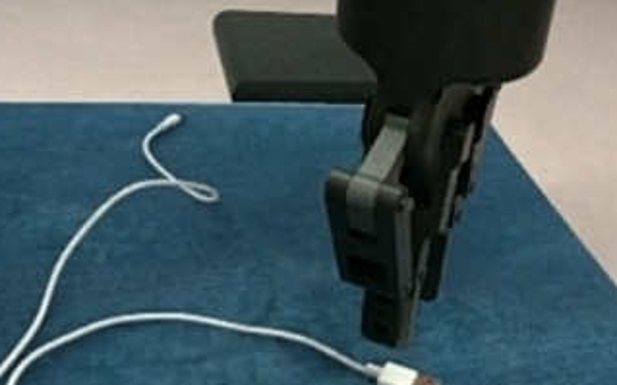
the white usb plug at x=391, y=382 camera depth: 35.2 cm
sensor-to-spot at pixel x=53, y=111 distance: 59.1 cm
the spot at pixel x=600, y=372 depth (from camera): 36.9 cm
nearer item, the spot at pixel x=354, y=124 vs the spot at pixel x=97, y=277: the spot at pixel x=97, y=277
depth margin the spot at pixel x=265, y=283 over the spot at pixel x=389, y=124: 17.0 cm
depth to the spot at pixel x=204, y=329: 39.2 cm
